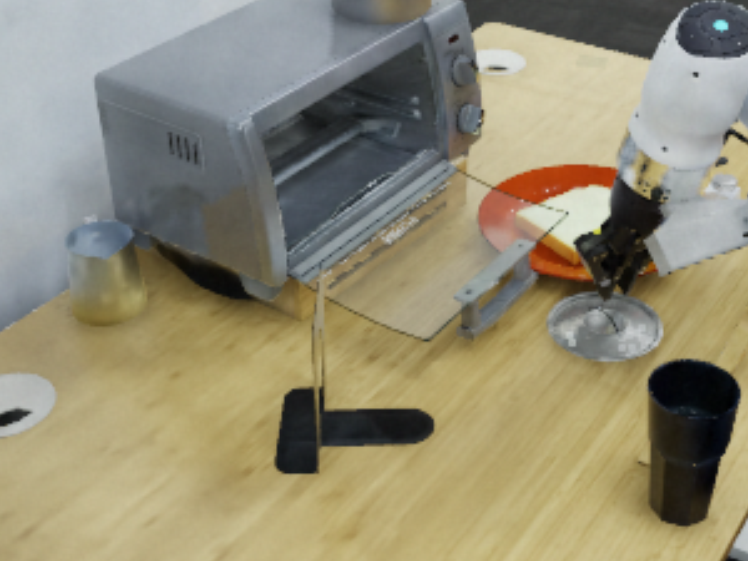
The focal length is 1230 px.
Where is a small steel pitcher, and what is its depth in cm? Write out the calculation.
Location: (113, 292)
Endpoints: (102, 222), (110, 326)
Span in pixels = sqrt((110 - 102)^2 + (326 - 222)^2) = 104 px
Real span ≈ 11.0 cm
Depth = focal length * real span / span in pixels = 1230 * 11.0 / 104 = 130.1 cm
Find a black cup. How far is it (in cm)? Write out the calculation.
Location: (691, 407)
Endpoints: (693, 359), (693, 522)
Span in pixels = 522 - 359 = 163 px
Real span ≈ 14.1 cm
Depth = focal length * real span / span in pixels = 1230 * 14.1 / 163 = 106.4 cm
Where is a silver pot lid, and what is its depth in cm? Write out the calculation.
Location: (587, 332)
Endpoints: (546, 326), (662, 326)
Span in pixels = 662 - 546 = 116 px
Real span ≈ 12.3 cm
Depth = focal length * real span / span in pixels = 1230 * 12.3 / 116 = 130.4 cm
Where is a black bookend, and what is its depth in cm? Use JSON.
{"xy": [375, 427], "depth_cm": 115.2}
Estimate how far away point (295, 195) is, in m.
1.383
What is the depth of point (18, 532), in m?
1.028
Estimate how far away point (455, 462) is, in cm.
111.7
